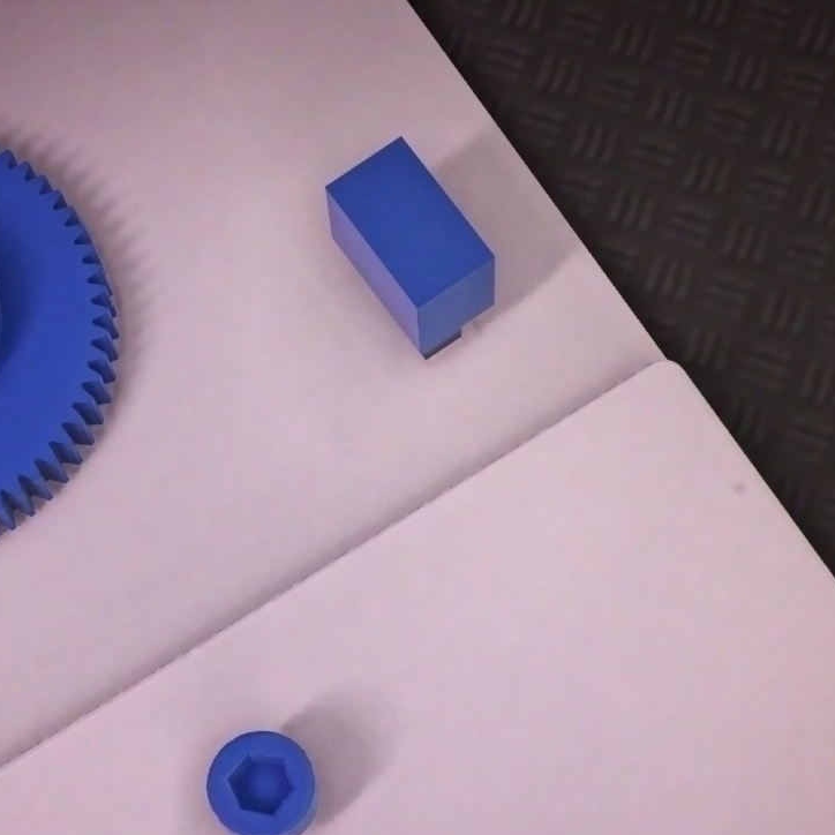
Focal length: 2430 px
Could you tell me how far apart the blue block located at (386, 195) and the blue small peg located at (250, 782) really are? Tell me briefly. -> I'd say 7.7 cm.
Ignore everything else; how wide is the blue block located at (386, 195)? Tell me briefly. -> Approximately 2.6 cm.
